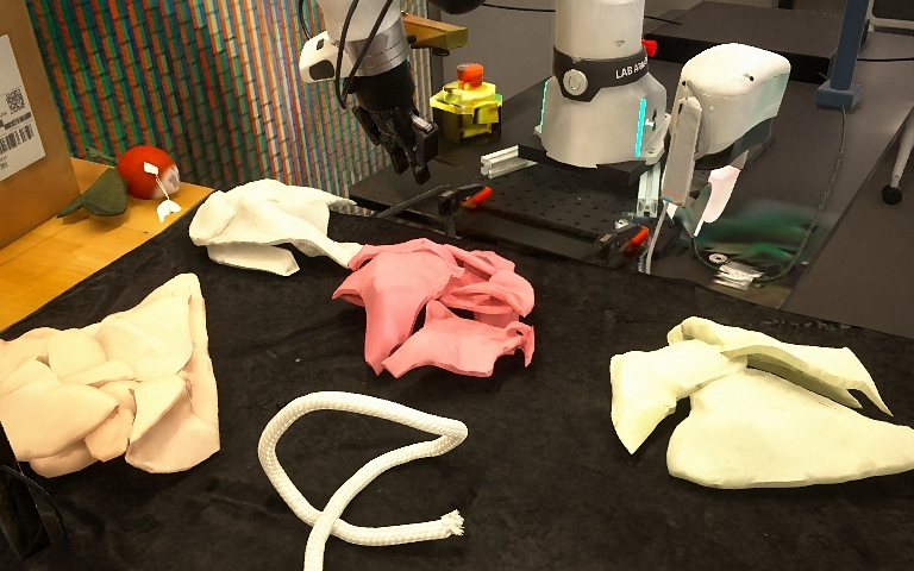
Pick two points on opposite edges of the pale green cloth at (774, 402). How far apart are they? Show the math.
Physical size ≈ 22.3 cm
Endpoints: (611, 402), (882, 402)
Size in the image = 882 - 611 = 271 px
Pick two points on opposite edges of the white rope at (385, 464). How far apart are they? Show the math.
Physical size ≈ 13.9 cm
Endpoints: (278, 491), (453, 448)
Size in the image = √((453 - 278)² + (491 - 448)²) = 180 px
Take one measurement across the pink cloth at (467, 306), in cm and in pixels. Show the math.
Physical size ≈ 15.8 cm
Endpoints: (365, 308), (532, 306)
Size in the image = √((532 - 365)² + (308 - 306)²) = 167 px
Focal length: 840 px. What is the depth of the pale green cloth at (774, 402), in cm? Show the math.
Distance from the camera = focal length × physical size / size in the image = 840 × 22.3 / 271 = 69.1 cm
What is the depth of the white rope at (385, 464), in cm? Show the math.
Distance from the camera = focal length × physical size / size in the image = 840 × 13.9 / 180 = 64.9 cm
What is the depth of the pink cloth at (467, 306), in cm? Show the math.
Distance from the camera = focal length × physical size / size in the image = 840 × 15.8 / 167 = 79.5 cm
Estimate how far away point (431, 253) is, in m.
0.836
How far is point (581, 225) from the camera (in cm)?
106.0
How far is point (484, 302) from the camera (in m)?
0.826
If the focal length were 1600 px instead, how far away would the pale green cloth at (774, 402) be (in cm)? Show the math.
Distance from the camera = focal length × physical size / size in the image = 1600 × 22.3 / 271 = 131.7 cm
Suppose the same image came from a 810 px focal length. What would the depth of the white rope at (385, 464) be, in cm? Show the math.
Distance from the camera = focal length × physical size / size in the image = 810 × 13.9 / 180 = 62.5 cm
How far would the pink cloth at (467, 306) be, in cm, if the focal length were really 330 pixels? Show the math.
Distance from the camera = focal length × physical size / size in the image = 330 × 15.8 / 167 = 31.2 cm
